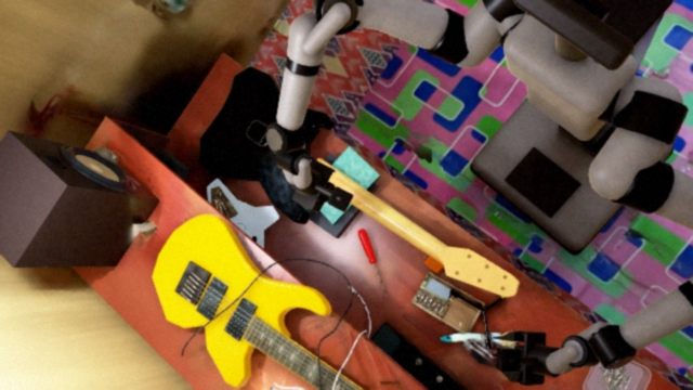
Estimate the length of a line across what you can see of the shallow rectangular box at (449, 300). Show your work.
Physical size ~ 9.3 cm
Opposite edges: (438, 320), (457, 287)
Size in the image = sqrt((457 - 438)**2 + (320 - 287)**2) = 38 px
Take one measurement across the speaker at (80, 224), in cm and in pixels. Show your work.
Physical size ~ 26.9 cm
Opposite edges: (80, 148), (80, 267)
Size in the image = 267 - 148 = 119 px
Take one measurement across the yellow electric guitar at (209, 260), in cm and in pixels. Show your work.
Physical size ~ 23.4 cm
Opposite edges: (160, 300), (238, 239)
Size in the image = sqrt((238 - 160)**2 + (300 - 239)**2) = 99 px
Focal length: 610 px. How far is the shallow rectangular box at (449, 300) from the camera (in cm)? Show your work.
Distance from the camera = focal length * physical size / size in the image = 610 * 9.3 / 38 = 149.3 cm
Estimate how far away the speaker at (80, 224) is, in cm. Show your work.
Distance from the camera = focal length * physical size / size in the image = 610 * 26.9 / 119 = 137.9 cm
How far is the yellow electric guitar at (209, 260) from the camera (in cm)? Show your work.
Distance from the camera = focal length * physical size / size in the image = 610 * 23.4 / 99 = 144.2 cm
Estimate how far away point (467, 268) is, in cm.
137.7
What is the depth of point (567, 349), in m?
1.118
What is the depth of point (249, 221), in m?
1.664
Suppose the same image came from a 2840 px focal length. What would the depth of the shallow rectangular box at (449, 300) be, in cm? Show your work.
Distance from the camera = focal length * physical size / size in the image = 2840 * 9.3 / 38 = 695.1 cm
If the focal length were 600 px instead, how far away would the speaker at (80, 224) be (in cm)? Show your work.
Distance from the camera = focal length * physical size / size in the image = 600 * 26.9 / 119 = 135.6 cm
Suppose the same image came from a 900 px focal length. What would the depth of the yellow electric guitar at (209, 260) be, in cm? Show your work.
Distance from the camera = focal length * physical size / size in the image = 900 * 23.4 / 99 = 212.7 cm
